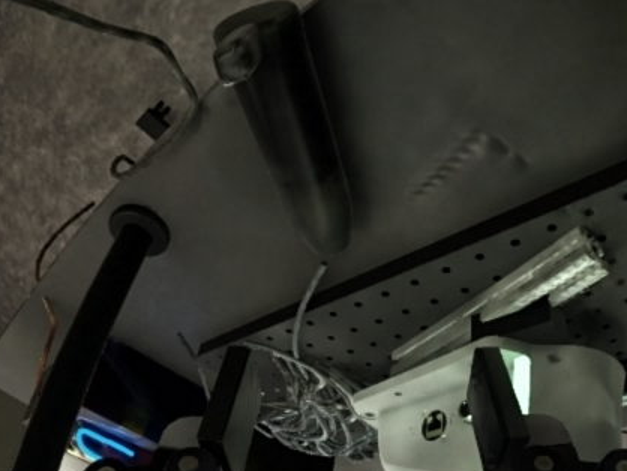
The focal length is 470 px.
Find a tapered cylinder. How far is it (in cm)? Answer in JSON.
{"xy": [275, 107], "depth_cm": 19.8}
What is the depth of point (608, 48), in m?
0.190
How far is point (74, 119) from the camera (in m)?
1.268
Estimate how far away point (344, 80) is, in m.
0.226
